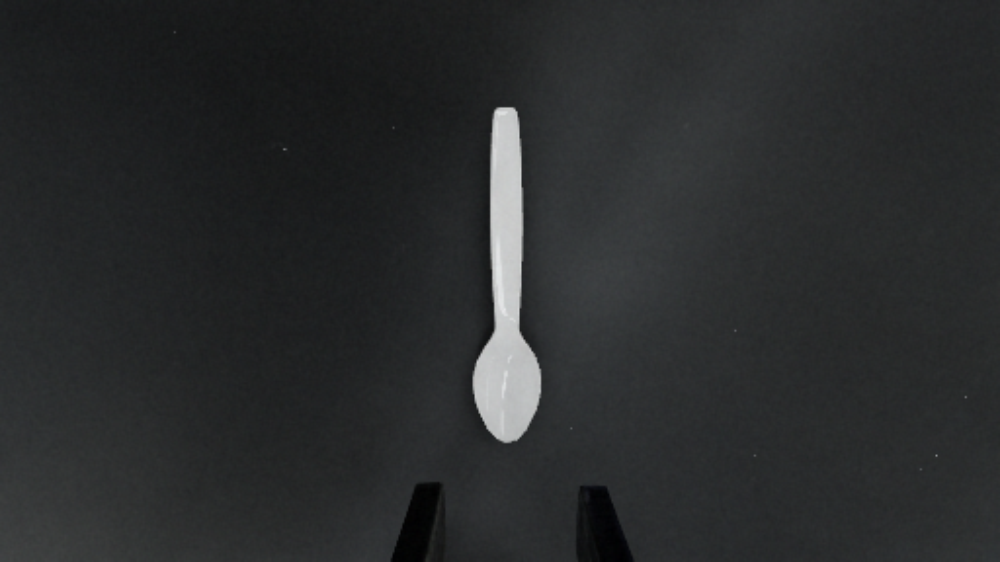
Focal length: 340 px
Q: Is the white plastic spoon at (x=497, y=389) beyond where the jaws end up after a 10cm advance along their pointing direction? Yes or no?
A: No.
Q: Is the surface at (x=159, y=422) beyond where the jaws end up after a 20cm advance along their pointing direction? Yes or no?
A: No.
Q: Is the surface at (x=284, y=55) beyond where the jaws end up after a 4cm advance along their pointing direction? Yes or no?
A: Yes.
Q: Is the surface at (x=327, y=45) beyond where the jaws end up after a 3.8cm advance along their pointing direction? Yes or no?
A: Yes.
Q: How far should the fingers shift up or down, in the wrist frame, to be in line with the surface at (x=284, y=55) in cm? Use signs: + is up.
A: +14
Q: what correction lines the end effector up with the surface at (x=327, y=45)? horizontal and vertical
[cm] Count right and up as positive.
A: -7, +14
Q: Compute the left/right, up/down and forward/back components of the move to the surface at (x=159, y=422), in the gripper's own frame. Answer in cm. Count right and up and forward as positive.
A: -18, -3, +8
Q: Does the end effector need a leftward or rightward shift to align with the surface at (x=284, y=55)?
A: left
